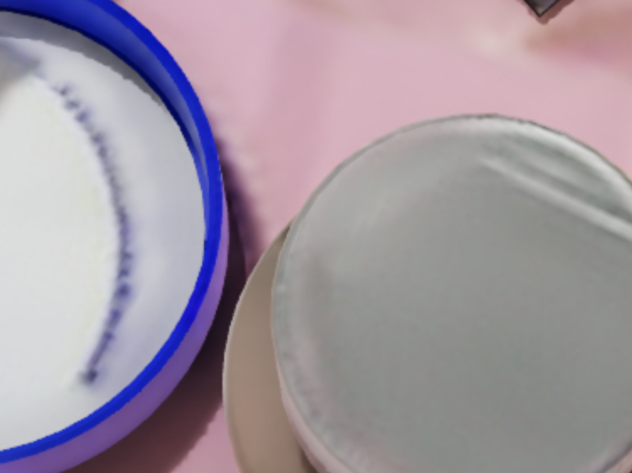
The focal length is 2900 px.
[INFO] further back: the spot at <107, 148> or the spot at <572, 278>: The spot at <107, 148>.
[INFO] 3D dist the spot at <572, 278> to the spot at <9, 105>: 13.2 cm.
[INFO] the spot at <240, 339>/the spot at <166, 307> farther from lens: The spot at <166, 307>.
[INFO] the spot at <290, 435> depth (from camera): 32.8 cm.
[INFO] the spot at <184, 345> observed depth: 39.5 cm.
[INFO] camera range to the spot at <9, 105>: 41.5 cm.
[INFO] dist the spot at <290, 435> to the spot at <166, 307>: 8.1 cm.
